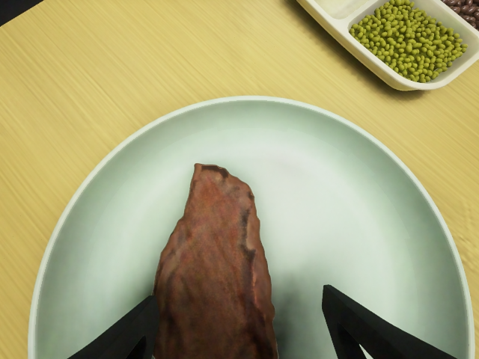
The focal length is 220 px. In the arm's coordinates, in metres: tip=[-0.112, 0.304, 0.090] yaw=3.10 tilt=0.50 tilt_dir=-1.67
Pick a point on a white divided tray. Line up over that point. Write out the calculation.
White divided tray: pixel (366, 56)
Where the gripper would land: (238, 288)
Offset right in the picture ≈ 0.097 m
Offset up in the picture ≈ 0.145 m
Picture right, in the arm's axes = (cos(yaw), sin(yaw)) = (cos(3.10), sin(3.10)) = (-0.999, 0.042)
Picture up, in the arm's axes = (-sin(yaw), cos(yaw)) = (-0.042, -0.999)
Move = offset right × picture right + offset up × picture up = 0.097 × (-0.999, 0.042) + 0.145 × (-0.042, -0.999) = (-0.103, -0.141) m
New position = tip + move = (-0.112, 0.304) + (-0.103, -0.141) = (-0.215, 0.163) m
Distance to move = √((-0.103)² + (-0.141)²) = 0.175 m
Lined up already (within 0.02 m)? 0.175 ≥ 0.02, so no
